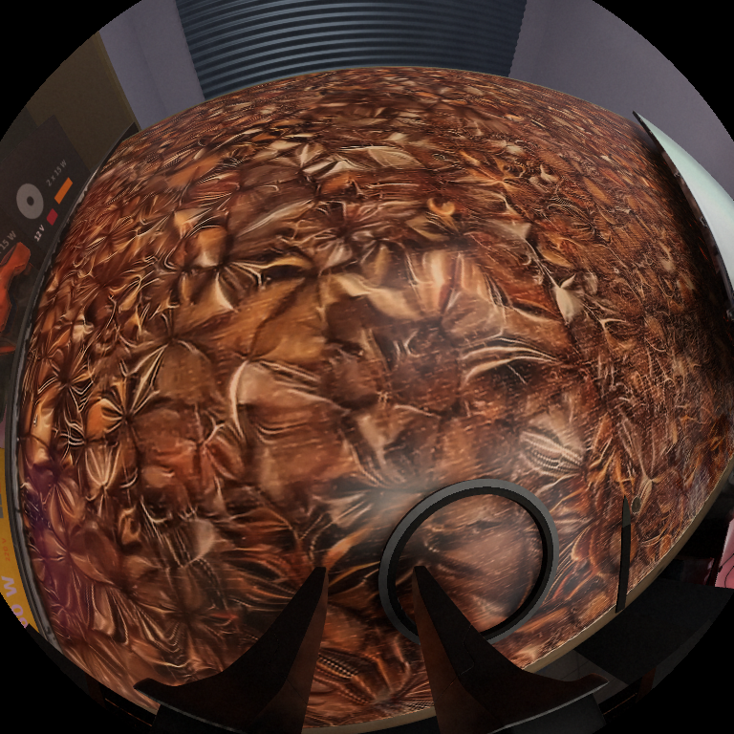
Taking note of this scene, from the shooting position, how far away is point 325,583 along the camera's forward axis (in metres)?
0.09

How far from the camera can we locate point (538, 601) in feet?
0.32

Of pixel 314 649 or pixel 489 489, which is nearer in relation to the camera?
pixel 314 649

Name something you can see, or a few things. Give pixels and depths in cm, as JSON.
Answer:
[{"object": "dark pointed blade", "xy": [625, 572], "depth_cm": 9.7}, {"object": "dark grey ring", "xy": [409, 629], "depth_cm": 9.6}]

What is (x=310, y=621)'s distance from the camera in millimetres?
64

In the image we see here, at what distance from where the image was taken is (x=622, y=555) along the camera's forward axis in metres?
0.10

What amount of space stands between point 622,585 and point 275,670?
0.19 m

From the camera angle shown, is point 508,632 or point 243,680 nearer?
point 243,680

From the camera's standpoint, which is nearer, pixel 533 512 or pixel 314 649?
pixel 314 649

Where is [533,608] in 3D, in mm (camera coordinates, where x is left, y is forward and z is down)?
(-82, 96, 119)

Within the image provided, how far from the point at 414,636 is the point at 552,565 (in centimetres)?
7.5

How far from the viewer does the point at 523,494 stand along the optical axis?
4.64 inches

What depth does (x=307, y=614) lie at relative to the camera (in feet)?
0.22

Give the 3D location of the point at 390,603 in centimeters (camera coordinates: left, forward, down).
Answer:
(-1.0, 10.2, 10.4)

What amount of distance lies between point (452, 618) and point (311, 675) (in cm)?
5.1

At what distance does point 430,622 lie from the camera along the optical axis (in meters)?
0.07

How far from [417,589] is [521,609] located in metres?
0.07

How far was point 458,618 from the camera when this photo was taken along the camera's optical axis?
2.48 inches
